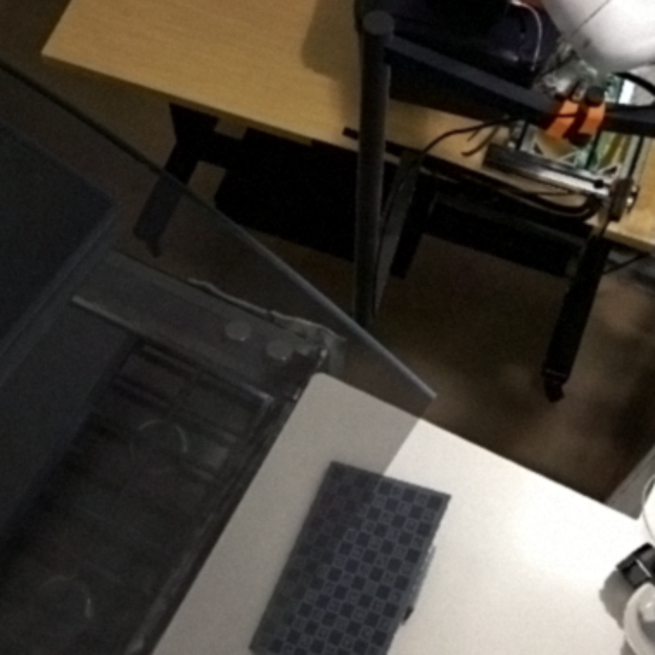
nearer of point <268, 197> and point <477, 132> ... point <477, 132>
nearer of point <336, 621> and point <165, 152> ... point <336, 621>
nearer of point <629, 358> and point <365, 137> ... point <365, 137>
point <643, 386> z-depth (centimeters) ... 246
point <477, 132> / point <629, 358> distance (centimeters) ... 88
